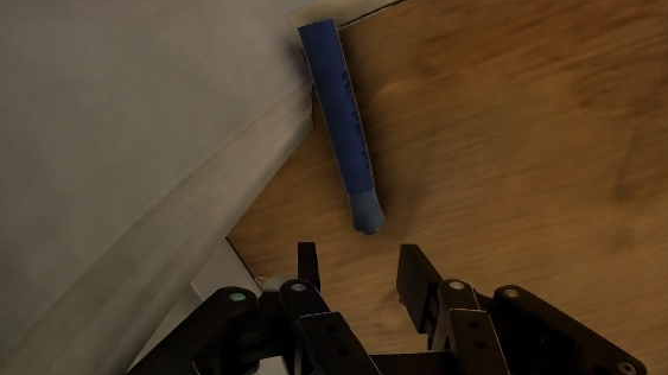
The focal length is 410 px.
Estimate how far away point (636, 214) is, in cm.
18.5
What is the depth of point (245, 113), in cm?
13.3
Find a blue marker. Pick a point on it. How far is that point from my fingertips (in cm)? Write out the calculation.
Where the fingertips would meet: at (355, 263), depth ≈ 17.2 cm
Blue marker: at (318, 52), depth ≈ 17.7 cm
Forward = object depth - fingertip depth = 17.7 - 17.2 = 0.5 cm
Right of the fingertips ≈ -1.5 cm
Down from the fingertips ≈ -9.7 cm
Straight-line distance = √(forward² + right² + down²) = √(0.5² + (-1.5)² + (-9.7)²) = 9.8 cm
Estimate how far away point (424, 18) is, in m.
0.171
